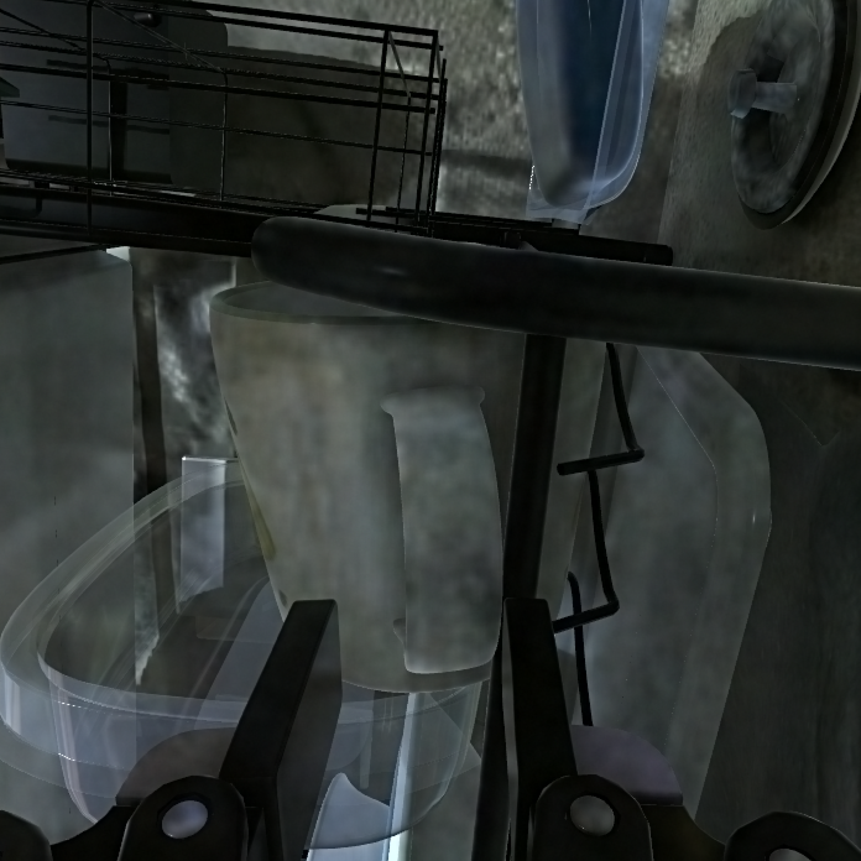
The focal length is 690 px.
The side of the gripper that the sink stopper is on is the right.
Pixel column 10, row 205 is located 165 millimetres from the end effector's fingertips.
The lateral shift required before the jaws line up with pixel column 593, row 552 is 66 millimetres right.
To face pixel column 723, row 823 head-on, the hand should translate 89 millimetres right and 118 millimetres down.
The axial distance from the jaws to the sink stopper is 129 millimetres.
